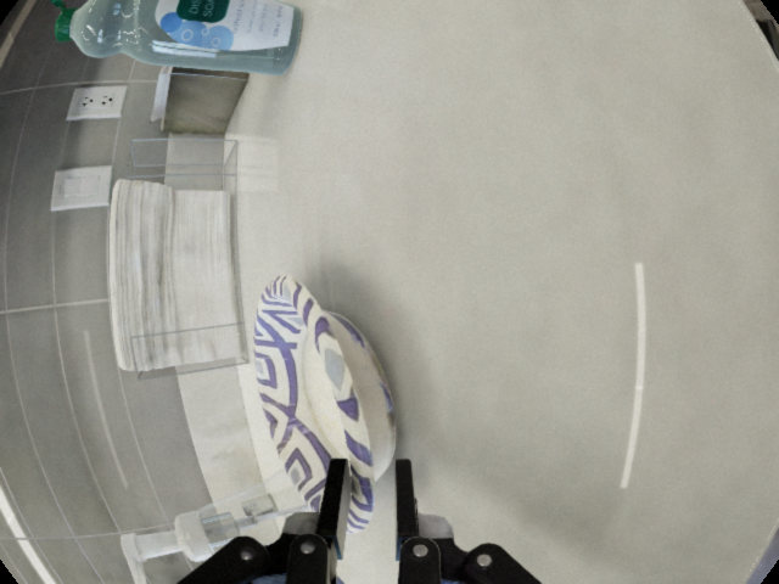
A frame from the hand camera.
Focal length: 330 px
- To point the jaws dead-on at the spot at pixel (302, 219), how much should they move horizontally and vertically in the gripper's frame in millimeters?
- It needs 53 mm left and 90 mm up.
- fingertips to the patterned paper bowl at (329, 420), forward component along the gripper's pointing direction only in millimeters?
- About 81 mm.
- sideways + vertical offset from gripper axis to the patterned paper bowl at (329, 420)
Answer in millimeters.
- You'd move 34 mm left and 40 mm down.
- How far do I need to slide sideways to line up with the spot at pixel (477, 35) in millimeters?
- It comes to 40 mm right.
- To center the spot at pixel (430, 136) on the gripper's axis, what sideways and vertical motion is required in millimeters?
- Approximately 24 mm right and 131 mm up.
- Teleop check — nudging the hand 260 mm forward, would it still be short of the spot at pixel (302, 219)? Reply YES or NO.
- NO
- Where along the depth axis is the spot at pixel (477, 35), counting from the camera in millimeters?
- 92 mm, roughly.
